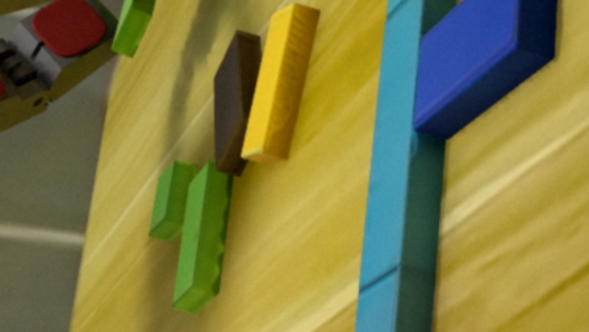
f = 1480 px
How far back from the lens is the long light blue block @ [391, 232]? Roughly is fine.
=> 41 cm
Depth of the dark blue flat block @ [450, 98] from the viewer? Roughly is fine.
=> 39 cm
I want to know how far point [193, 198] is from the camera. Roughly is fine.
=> 63 cm
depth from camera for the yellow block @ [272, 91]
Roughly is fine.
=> 56 cm
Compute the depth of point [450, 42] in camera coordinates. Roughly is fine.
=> 40 cm
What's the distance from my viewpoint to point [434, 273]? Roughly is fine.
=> 40 cm
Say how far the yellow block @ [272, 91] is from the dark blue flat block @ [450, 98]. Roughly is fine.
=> 17 cm
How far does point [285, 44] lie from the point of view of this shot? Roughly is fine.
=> 56 cm
